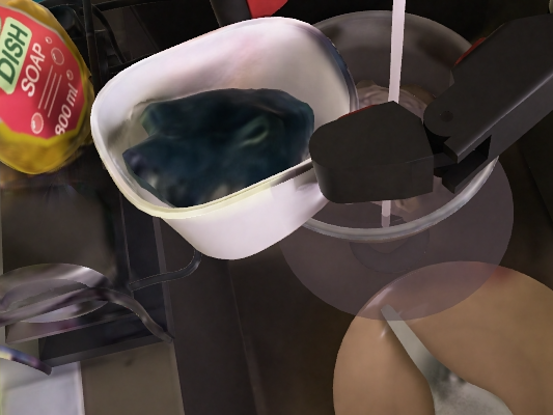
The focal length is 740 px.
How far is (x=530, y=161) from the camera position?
0.777 meters

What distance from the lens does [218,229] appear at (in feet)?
1.297

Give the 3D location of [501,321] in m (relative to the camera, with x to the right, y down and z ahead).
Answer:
(0.217, 0.109, 0.710)

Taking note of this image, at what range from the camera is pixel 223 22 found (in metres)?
0.423

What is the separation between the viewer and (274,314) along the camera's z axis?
76.1 cm

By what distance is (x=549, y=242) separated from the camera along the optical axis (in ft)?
2.446

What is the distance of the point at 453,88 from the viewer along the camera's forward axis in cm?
34.4

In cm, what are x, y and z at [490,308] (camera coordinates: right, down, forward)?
(20.7, 9.8, 71.3)

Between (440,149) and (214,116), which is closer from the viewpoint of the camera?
(440,149)

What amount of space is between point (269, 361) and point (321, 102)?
0.363 meters

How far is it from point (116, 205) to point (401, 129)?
0.254m

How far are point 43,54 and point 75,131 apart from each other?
74mm

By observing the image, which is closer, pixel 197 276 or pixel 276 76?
pixel 276 76

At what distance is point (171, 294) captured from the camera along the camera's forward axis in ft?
1.882

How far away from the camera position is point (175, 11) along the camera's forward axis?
74.5cm

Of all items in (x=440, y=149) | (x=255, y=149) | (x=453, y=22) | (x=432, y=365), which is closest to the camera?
(x=440, y=149)

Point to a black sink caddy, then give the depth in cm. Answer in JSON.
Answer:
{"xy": [55, 219], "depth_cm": 52.9}

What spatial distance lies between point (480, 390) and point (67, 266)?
1.380ft

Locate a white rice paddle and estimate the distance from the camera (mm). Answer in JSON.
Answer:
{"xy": [449, 399], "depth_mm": 679}
